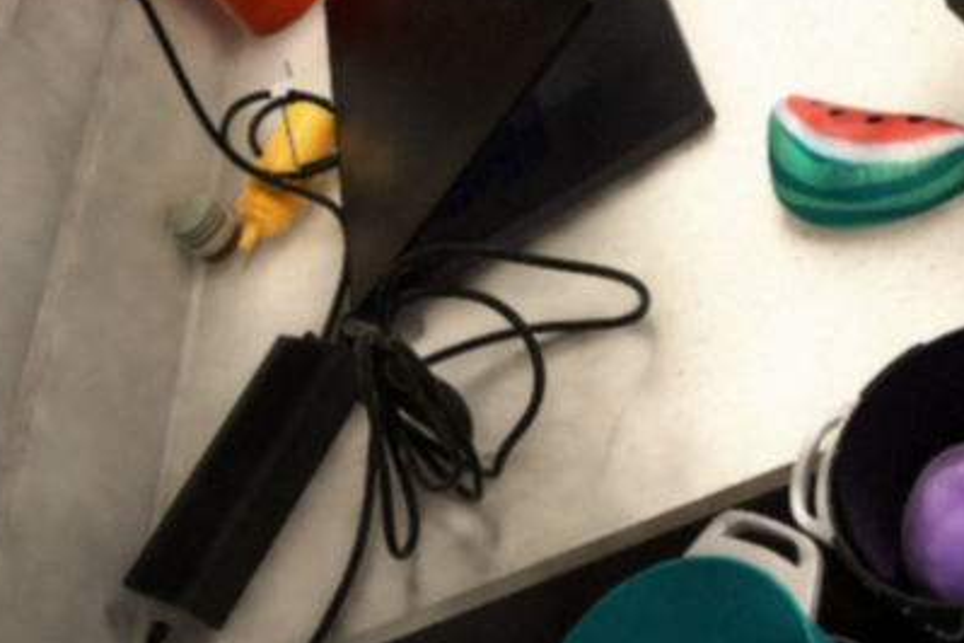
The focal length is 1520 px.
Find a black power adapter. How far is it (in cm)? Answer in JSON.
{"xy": [257, 462], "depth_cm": 82.7}
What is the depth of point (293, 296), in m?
0.955
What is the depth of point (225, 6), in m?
1.163
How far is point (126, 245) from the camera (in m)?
0.973
